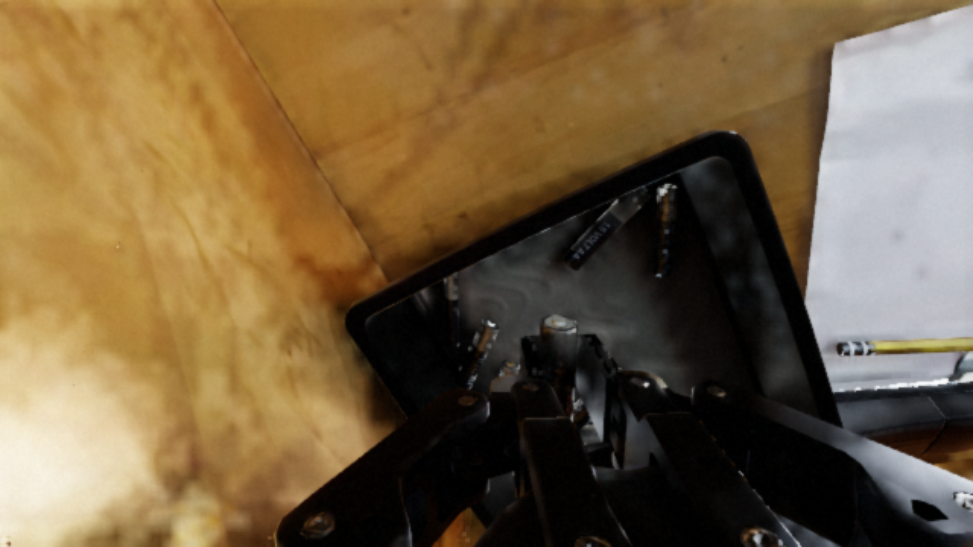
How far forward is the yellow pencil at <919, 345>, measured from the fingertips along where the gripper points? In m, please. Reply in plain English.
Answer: Ignoring sideways offset, the yellow pencil at <919, 345> is ahead of the fingertips along the gripper's pointing direction by 0.064 m.
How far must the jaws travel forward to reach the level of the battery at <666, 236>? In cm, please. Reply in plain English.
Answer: Along the tool axis, the battery at <666, 236> sits beyond the tool tip by 4.8 cm.
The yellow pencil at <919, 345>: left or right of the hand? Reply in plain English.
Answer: To bring the tool in line with the yellow pencil at <919, 345>, nudge it right.
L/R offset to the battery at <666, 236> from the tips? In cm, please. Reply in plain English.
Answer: The TCP must translate sideways to align with the battery at <666, 236>, by 5.8 cm right.
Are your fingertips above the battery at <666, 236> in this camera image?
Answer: No.
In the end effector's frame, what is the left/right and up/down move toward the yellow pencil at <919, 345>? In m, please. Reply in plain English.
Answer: To center the yellow pencil at <919, 345> on the tool axis, the gripper moves 0.207 m right and 0.024 m down.
